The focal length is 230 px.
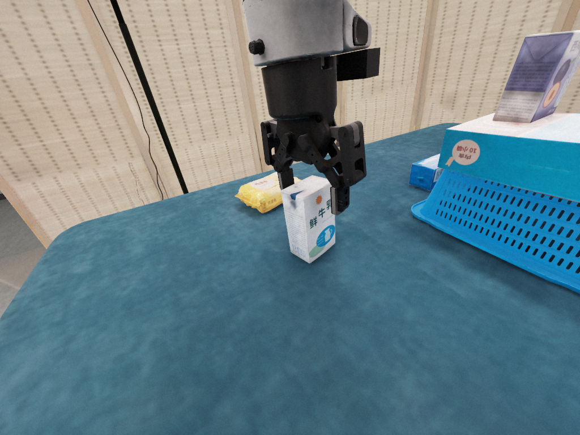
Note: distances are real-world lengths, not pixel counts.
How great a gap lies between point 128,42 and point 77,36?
26.9 cm

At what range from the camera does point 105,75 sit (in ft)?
2.667

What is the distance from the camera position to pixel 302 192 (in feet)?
0.967

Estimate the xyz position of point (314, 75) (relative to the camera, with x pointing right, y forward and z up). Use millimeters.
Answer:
(22, 204, 127)

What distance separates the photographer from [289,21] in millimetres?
178

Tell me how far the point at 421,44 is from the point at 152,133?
4.509 ft

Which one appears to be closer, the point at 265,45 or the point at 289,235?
the point at 265,45

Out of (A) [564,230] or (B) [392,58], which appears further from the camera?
(B) [392,58]

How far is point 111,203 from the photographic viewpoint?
0.975 meters

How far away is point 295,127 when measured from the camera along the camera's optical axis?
0.256 metres

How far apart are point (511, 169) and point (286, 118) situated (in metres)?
0.258

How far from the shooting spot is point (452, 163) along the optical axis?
310 mm

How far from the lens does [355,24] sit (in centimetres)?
21.7

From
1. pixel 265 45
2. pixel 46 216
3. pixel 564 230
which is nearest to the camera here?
pixel 265 45

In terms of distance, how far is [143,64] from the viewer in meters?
0.844

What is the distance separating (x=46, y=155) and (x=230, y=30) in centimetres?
82.9

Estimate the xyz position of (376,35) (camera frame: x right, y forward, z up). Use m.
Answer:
(0.415, 1.094, 0.874)
